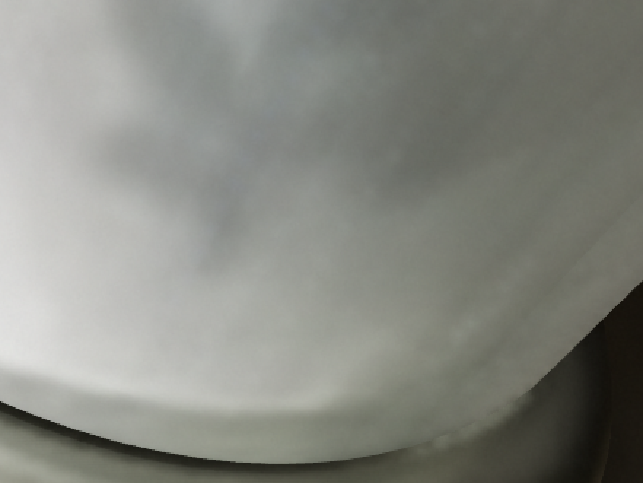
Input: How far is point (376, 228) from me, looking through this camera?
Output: 7.0 cm.
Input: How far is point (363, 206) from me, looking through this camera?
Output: 6.8 cm.
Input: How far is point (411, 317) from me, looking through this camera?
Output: 8.0 cm.
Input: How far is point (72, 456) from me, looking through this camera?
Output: 8.4 cm.
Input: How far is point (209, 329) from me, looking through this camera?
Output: 7.5 cm.
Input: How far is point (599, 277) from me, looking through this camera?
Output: 9.2 cm.
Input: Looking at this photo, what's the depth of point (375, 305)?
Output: 7.7 cm.
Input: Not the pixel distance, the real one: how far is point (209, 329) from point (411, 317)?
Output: 1.8 cm.
